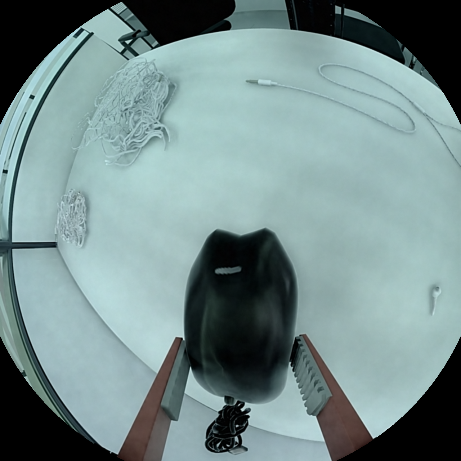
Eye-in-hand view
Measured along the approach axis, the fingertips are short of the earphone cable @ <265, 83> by 0.07 meters.
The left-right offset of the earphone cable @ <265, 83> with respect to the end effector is 0.03 meters right.
